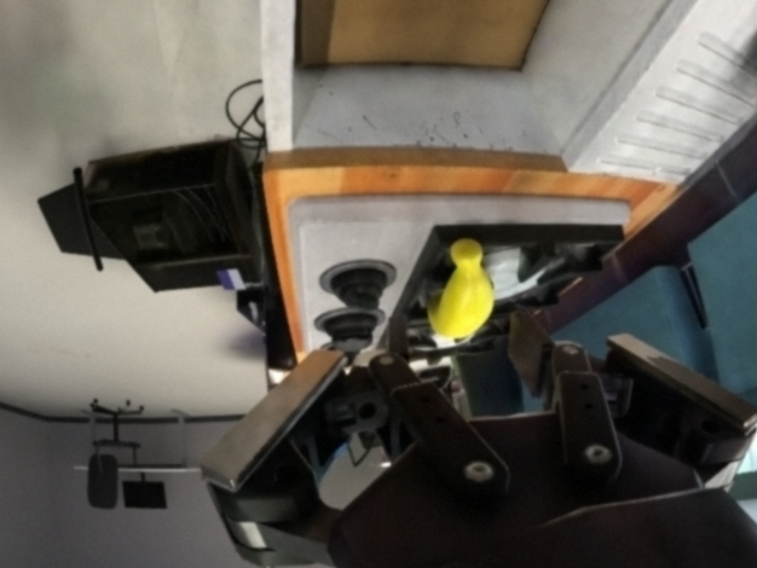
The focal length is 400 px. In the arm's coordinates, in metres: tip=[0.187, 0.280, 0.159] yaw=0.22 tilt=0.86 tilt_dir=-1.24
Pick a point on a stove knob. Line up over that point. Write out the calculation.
Stove knob: at (344, 326)
Where the gripper would land: (424, 183)
Gap right in the image ≈ -0.059 m
Gap up in the image ≈ -0.132 m
Image right, in the arm's axes = (cos(yaw), sin(yaw)) = (cos(0.22), sin(0.22)) = (0.976, 0.218)
Image up, in the arm's axes = (-sin(yaw), cos(yaw)) = (-0.218, 0.976)
Move = gap right × image right + gap up × image up = -0.059 × (0.976, 0.218) + (-0.132) × (-0.218, 0.976) = (-0.029, -0.142) m
Goal = tip + move = (0.187, 0.280) + (-0.029, -0.142) = (0.158, 0.138) m
Distance to move = √((-0.029)² + (-0.142)²) = 0.145 m
Already lined up (within 0.02 m)? 0.145 ≥ 0.02, so no
